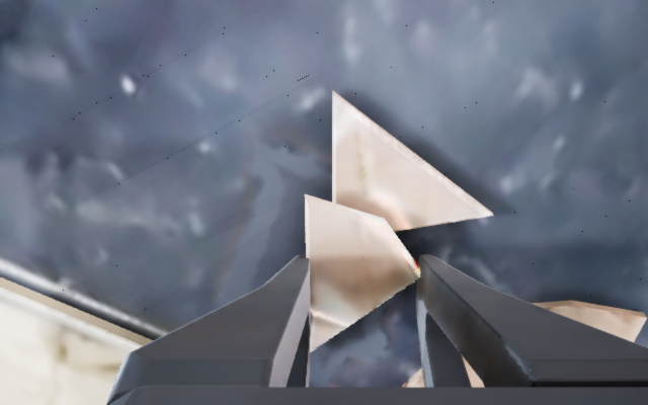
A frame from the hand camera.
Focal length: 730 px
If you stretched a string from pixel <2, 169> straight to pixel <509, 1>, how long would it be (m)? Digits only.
0.11
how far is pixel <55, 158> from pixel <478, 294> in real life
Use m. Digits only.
0.09
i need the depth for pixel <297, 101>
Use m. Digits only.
0.15
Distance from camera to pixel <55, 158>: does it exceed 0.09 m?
Yes
